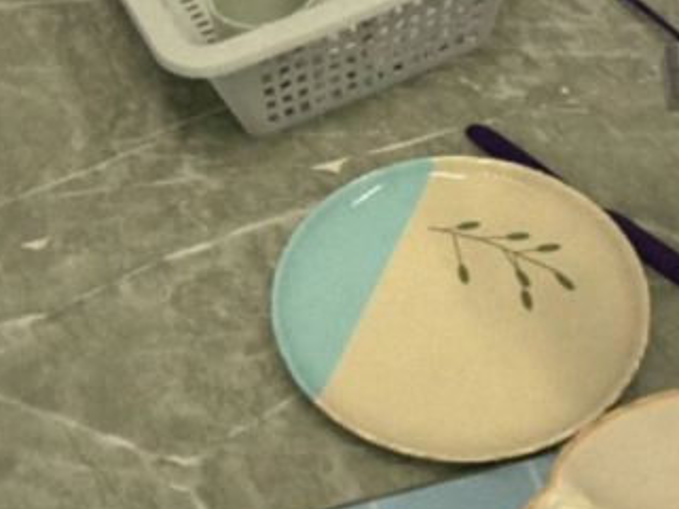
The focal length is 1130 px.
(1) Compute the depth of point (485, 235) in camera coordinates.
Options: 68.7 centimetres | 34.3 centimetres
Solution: 68.7 centimetres
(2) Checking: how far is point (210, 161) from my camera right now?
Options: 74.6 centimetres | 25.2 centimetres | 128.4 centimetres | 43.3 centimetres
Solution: 74.6 centimetres
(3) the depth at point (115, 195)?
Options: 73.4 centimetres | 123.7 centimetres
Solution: 73.4 centimetres
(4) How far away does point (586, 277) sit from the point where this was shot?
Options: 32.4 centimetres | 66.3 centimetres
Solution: 66.3 centimetres
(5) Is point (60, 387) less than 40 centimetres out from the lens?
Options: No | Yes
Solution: No
